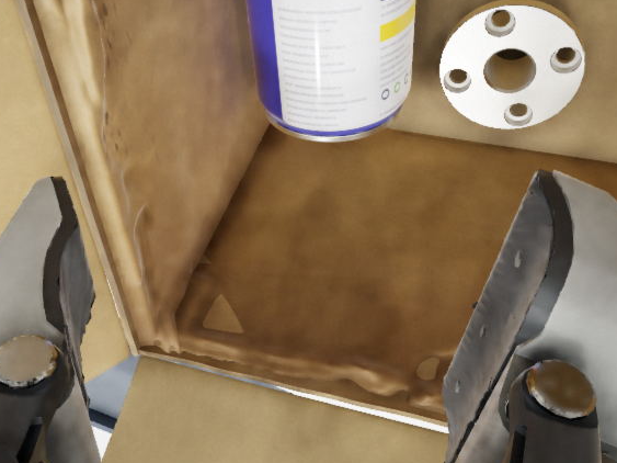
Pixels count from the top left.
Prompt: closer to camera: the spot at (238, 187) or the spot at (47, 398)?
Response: Should be the spot at (47, 398).

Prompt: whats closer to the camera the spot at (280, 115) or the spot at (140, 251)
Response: It's the spot at (140, 251).

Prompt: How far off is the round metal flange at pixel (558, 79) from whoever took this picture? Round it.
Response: 27 cm, roughly.

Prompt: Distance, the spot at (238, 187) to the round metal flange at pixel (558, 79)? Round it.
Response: 14 cm or so.

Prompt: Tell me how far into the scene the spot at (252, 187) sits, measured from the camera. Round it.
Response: 31 cm from the camera.

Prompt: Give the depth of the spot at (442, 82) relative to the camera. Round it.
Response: Depth: 28 cm.

